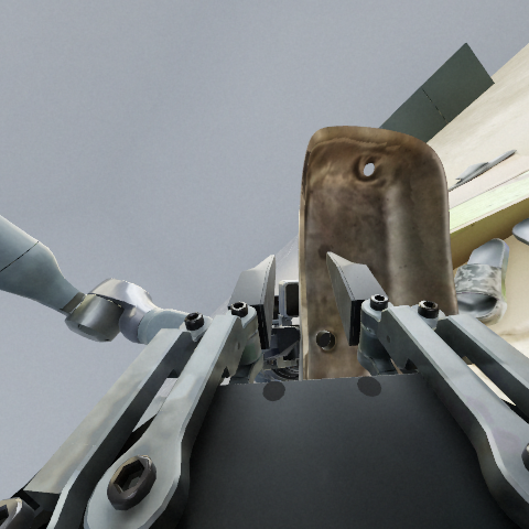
Question: sideways move needed to align with the spot at [428, 170]?
Answer: right 3.6 inches

Question: Please check if the fingers are aligned to the spot at [402, 245] within 2 inches. True or false?
Answer: false

Question: Before approaching the spot at [402, 150], how far must I move horizontally and vertically to be lined up?
Answer: right 2.9 inches / up 2.3 inches

